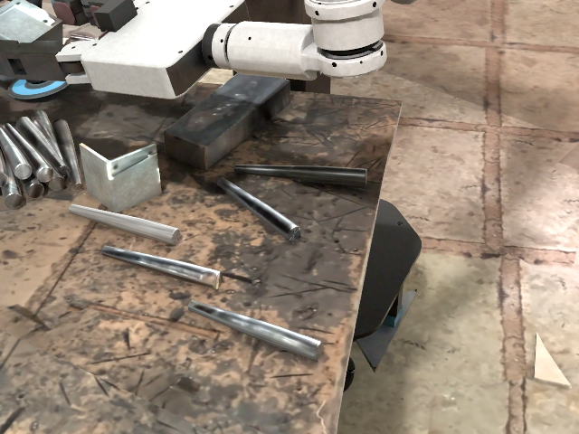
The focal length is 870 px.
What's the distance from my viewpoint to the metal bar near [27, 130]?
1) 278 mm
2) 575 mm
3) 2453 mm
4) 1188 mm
4
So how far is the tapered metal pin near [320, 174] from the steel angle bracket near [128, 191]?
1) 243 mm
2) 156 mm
1
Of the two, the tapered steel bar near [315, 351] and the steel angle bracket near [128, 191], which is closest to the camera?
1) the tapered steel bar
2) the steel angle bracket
1
